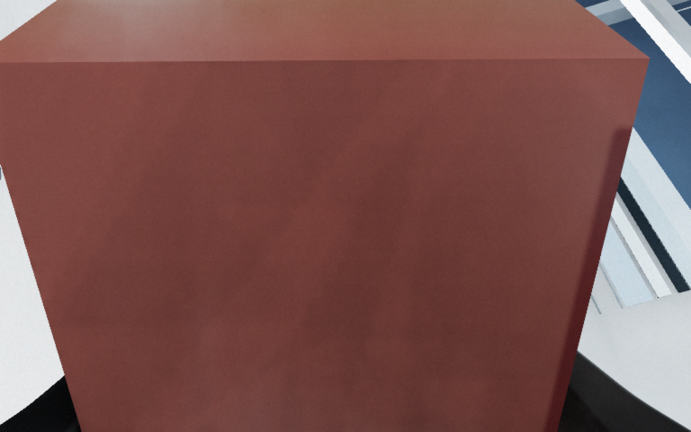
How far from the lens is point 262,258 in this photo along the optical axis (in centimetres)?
6.1

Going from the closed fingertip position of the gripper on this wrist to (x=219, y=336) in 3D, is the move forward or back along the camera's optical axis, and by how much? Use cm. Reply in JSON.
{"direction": "back", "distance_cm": 4.6}

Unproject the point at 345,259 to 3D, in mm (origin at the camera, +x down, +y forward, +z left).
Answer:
(4, 62, 0)

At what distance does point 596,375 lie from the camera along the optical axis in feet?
0.269

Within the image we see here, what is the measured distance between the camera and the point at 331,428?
74mm

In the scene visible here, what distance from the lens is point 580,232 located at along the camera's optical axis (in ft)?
0.200

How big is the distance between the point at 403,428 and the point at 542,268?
0.99 inches

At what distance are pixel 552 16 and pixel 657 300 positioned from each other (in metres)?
1.035

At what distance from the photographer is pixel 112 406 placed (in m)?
0.071

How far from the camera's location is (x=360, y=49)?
0.177 ft

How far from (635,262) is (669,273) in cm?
5.1

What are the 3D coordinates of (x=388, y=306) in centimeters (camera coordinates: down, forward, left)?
(0.9, 6.5, -0.4)

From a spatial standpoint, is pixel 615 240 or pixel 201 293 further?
pixel 615 240

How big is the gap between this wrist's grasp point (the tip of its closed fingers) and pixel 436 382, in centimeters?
4.4

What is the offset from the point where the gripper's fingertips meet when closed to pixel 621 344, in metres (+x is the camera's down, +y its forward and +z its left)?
(0.166, 0.845, -0.401)

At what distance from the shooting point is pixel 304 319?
0.214 feet

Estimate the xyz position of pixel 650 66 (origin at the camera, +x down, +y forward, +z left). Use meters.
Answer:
(-0.304, 1.345, -0.621)

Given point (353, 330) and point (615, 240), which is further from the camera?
point (615, 240)

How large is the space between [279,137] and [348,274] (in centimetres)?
1.5

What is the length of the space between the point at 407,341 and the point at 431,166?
2.0 centimetres

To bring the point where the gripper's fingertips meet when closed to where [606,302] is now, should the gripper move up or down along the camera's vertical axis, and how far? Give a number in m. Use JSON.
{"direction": "down", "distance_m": 0.112}

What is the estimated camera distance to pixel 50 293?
63 mm

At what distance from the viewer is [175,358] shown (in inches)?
2.66

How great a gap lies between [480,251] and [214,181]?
0.082 feet
